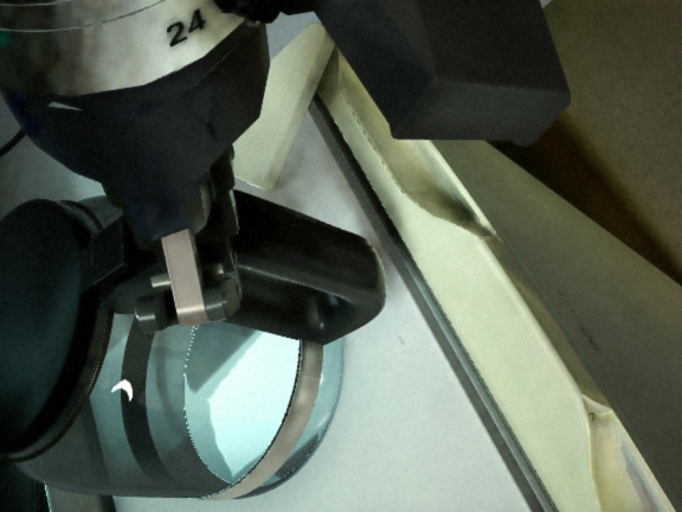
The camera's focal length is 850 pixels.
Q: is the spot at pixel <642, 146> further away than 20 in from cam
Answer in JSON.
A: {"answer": true}
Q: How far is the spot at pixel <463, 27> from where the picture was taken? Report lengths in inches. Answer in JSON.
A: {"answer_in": 7.3}
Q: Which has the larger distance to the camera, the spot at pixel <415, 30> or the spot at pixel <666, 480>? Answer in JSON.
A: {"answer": "spot at pixel <666, 480>"}
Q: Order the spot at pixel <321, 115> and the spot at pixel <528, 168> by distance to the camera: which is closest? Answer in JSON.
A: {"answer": "spot at pixel <321, 115>"}
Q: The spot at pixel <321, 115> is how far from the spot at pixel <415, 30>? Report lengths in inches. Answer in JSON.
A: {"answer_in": 14.4}
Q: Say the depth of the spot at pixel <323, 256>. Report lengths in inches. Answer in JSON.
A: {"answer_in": 14.4}
